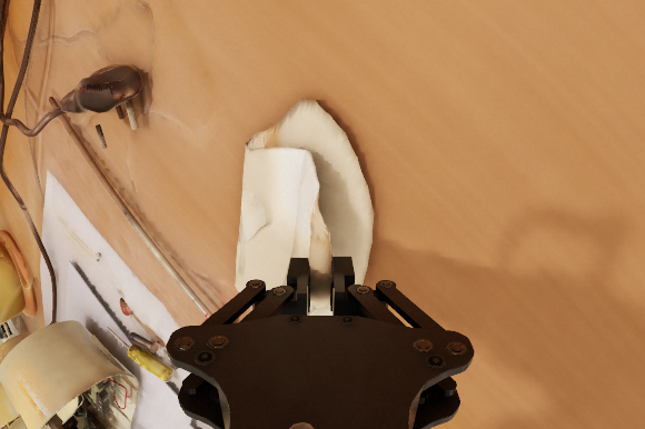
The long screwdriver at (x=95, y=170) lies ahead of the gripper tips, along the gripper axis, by 0.128 meters.
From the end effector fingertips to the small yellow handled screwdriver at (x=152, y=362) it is 0.264 meters.
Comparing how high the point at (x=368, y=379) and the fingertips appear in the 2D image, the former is lower.
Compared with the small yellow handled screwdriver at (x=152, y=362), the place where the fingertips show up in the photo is higher.
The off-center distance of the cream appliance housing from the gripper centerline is 0.256 meters left.
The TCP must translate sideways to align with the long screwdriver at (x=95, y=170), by 0.176 meters left.
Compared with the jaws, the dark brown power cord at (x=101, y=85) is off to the left.
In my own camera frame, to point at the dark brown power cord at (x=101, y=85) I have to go up.
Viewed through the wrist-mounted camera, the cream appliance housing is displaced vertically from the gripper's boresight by 0.191 meters down.
